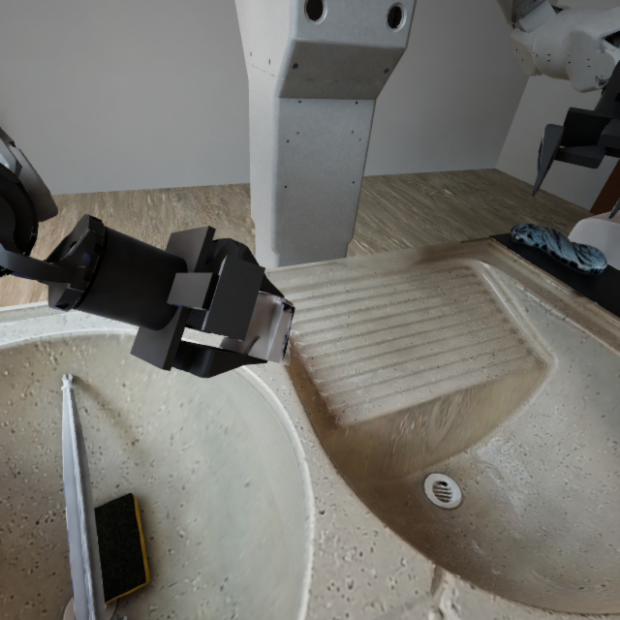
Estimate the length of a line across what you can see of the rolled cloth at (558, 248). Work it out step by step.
Physical span: about 4.9 cm
Endpoints: (554, 258), (564, 235)
Span in pixels = sqrt((564 - 554)^2 + (258 - 235)^2) = 25 px
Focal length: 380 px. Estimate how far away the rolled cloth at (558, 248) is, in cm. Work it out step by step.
Distance = focal length * physical span / span in pixels = 380 * 4.9 / 25 = 74.5 cm
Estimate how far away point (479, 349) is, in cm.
61.2
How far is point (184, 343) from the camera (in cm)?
28.3
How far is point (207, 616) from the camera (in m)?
0.415
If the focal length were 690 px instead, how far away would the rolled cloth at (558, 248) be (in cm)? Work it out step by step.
Distance = focal length * physical span / span in pixels = 690 * 4.9 / 25 = 135.2 cm
